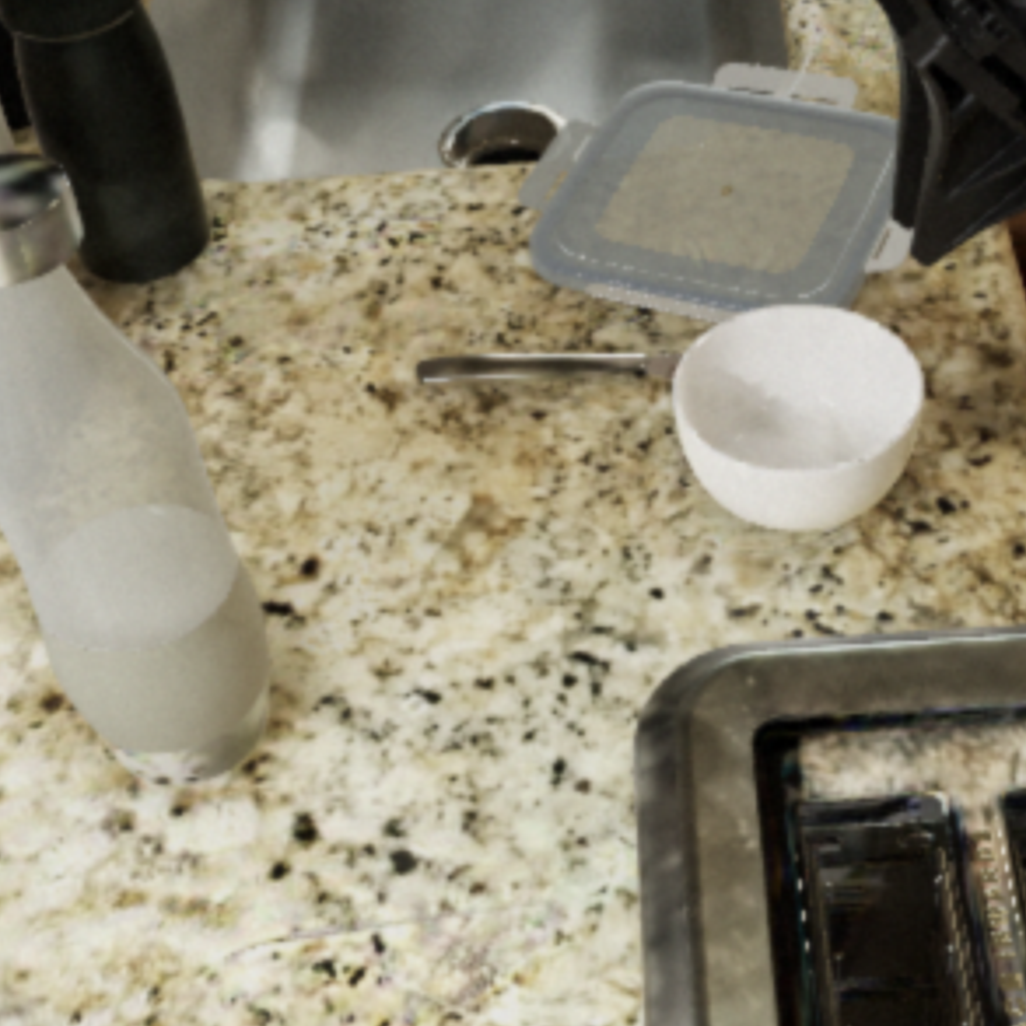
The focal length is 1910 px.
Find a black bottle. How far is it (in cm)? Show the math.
Location: (159, 225)
Opposite edges: (35, 131), (177, 91)
Size in pixels = sqrt((177 - 35)**2 + (131 - 91)**2) = 148 px
Actual size ~ 7.1 cm
Distance from the camera = focal length * actual size / size in pixels = 1910 * 7.1 / 148 = 91.6 cm
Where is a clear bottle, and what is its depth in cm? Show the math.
Location: (78, 537)
Opposite edges: (18, 561), (211, 486)
Size in pixels = sqrt((211 - 18)**2 + (561 - 486)**2) = 207 px
Actual size ~ 7.2 cm
Distance from the camera = focal length * actual size / size in pixels = 1910 * 7.2 / 207 = 66.4 cm
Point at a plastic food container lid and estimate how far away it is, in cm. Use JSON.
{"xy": [810, 243], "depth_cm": 96.1}
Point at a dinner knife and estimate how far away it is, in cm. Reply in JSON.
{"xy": [520, 369], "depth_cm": 91.6}
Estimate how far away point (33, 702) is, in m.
0.806
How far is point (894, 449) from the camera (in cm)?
79.5
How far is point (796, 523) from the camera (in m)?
0.814
